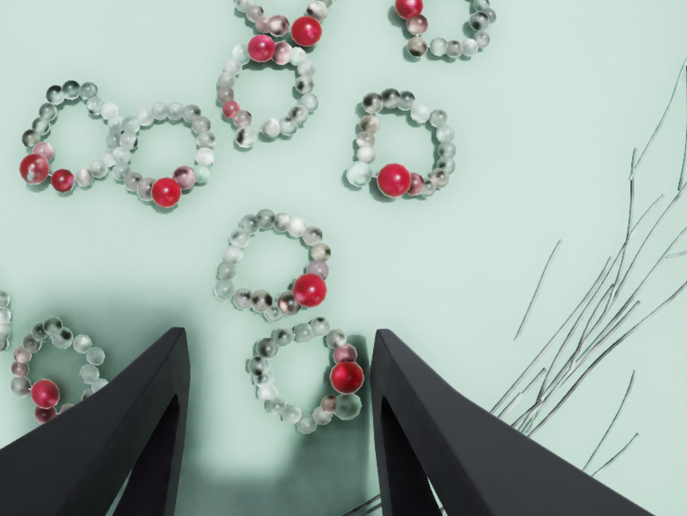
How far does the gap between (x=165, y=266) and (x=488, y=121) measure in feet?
0.293

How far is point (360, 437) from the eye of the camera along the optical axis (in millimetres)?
131

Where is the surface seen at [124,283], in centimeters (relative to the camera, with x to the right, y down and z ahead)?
(-5.3, 0.7, 12.5)

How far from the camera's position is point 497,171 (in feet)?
0.444

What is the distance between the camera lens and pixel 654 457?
14.0 cm

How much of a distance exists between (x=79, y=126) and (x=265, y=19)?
0.055 m

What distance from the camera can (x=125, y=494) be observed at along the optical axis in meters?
0.092

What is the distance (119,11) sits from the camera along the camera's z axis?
0.411ft

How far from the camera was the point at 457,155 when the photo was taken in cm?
13.4

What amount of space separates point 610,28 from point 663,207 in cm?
5.4

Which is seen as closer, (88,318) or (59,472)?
(59,472)

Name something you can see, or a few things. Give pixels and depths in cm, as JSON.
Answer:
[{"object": "beaded ring", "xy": [349, 404], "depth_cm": 12.3}]

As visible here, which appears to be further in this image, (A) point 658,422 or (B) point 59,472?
(A) point 658,422

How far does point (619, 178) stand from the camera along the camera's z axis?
13.9 centimetres

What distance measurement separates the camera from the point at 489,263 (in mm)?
135

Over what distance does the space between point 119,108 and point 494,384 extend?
0.118m

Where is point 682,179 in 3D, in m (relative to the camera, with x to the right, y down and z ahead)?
(0.101, -0.021, 0.140)
